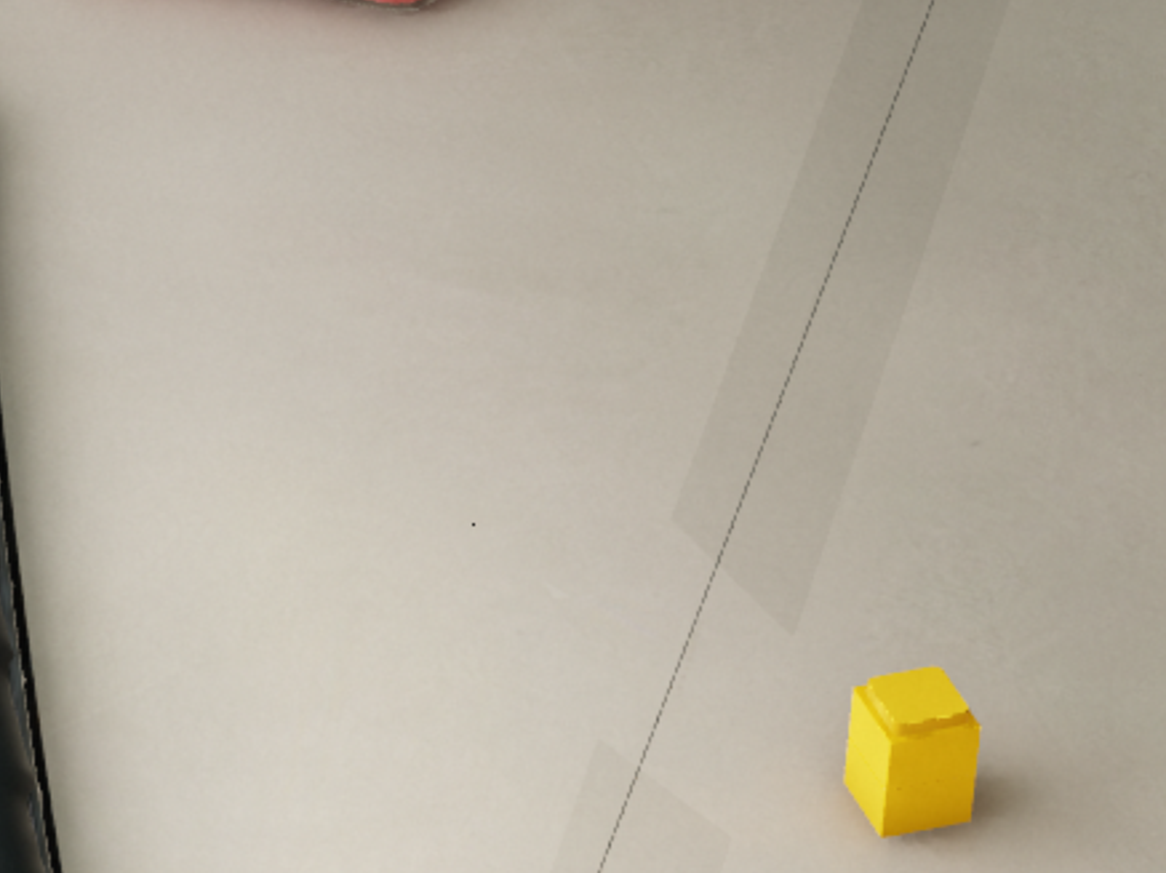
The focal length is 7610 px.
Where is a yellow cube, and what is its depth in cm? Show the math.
Position in the image: (929, 767)
Edge pixels: (904, 832), (921, 667)
Span in the image = sqrt((921 - 904)^2 + (832 - 667)^2) = 166 px
Real span: about 5.3 cm
Distance = focal length * real span / span in the image = 7610 * 5.3 / 166 = 243.0 cm
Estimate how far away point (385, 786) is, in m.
2.47
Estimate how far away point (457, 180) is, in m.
2.76
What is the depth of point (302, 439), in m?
2.62
